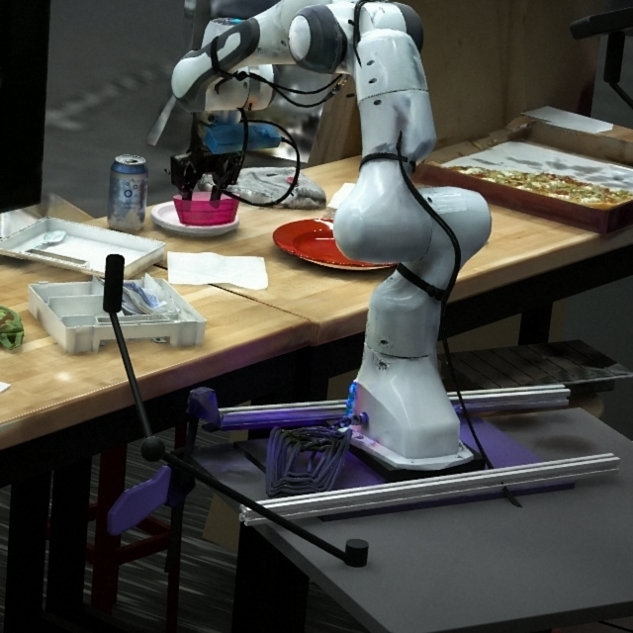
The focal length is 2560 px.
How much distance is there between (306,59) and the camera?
390.1 cm

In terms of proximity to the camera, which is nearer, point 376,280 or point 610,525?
point 610,525

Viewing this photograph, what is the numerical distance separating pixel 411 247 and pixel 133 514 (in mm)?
586

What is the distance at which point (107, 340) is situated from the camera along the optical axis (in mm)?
3914

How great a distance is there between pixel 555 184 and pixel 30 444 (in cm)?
158.5

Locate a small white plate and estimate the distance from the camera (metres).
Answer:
[164, 215], 4.520 metres

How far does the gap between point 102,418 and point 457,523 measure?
1.783 ft

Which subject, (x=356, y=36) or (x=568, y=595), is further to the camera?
(x=356, y=36)

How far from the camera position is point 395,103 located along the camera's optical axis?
150.28 inches

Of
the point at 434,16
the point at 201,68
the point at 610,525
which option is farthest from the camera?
the point at 434,16

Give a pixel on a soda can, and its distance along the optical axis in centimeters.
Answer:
[131, 173], 441.2 centimeters

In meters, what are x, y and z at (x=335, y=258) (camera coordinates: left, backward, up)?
(-0.033, -4.399, 0.099)

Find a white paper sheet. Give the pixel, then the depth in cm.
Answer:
[200, 270], 427.9 cm

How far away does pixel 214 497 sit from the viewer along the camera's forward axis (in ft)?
17.986

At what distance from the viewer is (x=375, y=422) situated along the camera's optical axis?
387.4cm

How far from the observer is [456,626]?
341.1cm

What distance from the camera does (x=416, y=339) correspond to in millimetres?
3852

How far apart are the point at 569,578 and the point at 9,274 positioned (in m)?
1.127

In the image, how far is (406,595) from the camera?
3487 millimetres

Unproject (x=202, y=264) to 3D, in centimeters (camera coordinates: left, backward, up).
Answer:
(19.2, -431.0, 8.7)

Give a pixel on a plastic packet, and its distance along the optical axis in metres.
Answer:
[130, 285], 3.962 metres
